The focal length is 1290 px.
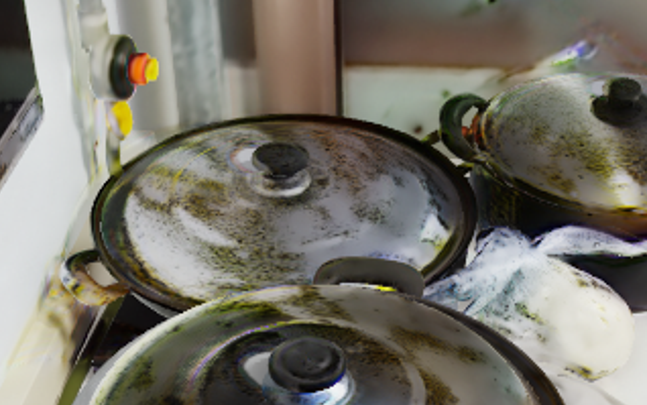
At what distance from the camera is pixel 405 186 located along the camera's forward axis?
1.162m

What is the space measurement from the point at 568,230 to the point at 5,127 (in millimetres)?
506

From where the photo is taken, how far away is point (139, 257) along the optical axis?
3.573 ft

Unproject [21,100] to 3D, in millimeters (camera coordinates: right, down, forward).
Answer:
(-200, -67, 866)

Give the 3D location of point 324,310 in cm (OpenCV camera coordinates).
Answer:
(0.1, 6.7, 80.0)

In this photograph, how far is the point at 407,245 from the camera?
3.588 ft

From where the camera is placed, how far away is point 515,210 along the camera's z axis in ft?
3.801

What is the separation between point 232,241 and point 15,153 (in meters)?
0.265

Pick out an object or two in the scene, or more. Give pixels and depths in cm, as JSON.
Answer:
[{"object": "wok", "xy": [456, 171], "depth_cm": 121.2}, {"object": "gas fixture", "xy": [110, 51], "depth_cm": 114.6}, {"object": "plastic bag", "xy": [572, 304], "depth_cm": 108.5}]

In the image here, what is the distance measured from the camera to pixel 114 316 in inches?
45.75

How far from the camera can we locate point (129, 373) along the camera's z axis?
0.756 meters

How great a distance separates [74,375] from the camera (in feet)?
3.637

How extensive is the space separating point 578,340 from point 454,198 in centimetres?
18.2

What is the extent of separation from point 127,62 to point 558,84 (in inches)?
16.26

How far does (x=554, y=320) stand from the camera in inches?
42.40
